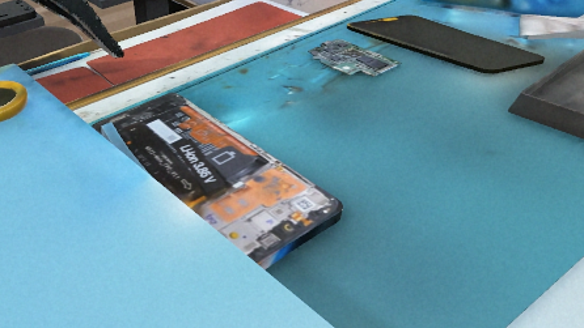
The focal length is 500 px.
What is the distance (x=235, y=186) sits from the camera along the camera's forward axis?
0.287 m

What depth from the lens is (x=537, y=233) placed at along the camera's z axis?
0.957ft

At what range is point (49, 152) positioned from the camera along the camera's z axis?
0.602 feet

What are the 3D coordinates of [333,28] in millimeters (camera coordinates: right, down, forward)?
(34, -131, 494)

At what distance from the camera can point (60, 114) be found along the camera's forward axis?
206 mm

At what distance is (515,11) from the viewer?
52.4cm

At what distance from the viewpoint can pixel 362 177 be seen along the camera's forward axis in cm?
31.6

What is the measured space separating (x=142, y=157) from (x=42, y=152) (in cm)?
11.8

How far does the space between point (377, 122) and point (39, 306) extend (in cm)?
27.7

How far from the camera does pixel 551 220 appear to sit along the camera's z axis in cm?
30.1

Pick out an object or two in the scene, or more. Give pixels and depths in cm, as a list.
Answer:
- small circuit board [371, 63]: 42.8 cm
- yellow tape roll [1, 96]: 21.2 cm
- crumpled cloth [583, 30]: 48.4 cm

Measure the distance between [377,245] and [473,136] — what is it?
0.412 ft

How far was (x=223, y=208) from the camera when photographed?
10.70 inches

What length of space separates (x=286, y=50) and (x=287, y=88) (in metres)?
0.069

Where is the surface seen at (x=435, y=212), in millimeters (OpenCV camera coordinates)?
(72, 25, 297)
